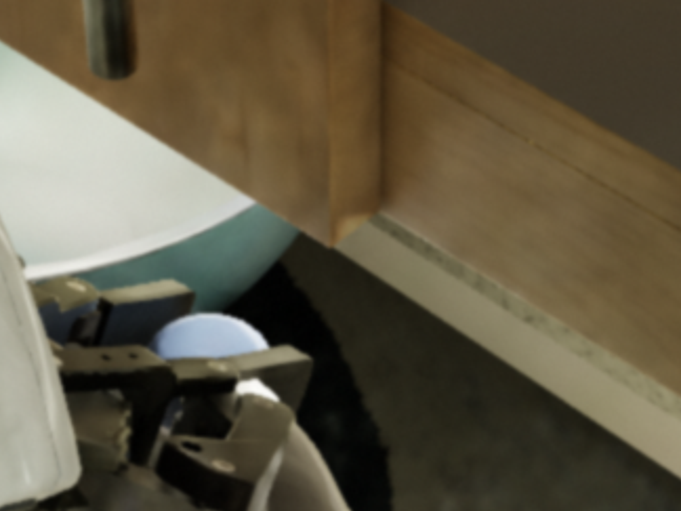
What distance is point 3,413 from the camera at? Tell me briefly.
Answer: Relative to the camera, point 3,413 sits at a depth of 27.2 inches.
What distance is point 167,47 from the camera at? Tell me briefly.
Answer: Relative to the camera, point 167,47 sits at a depth of 34.7 inches.
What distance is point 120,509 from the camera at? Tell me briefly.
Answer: Relative to the camera, point 120,509 sits at a depth of 31.5 inches.
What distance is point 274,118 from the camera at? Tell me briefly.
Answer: Relative to the camera, point 274,118 sits at a depth of 34.1 inches.
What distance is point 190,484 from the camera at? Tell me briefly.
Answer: Relative to the camera, point 190,484 sits at a depth of 31.4 inches.
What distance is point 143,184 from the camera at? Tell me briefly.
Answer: Relative to the camera, point 143,184 sits at a depth of 52.7 inches.
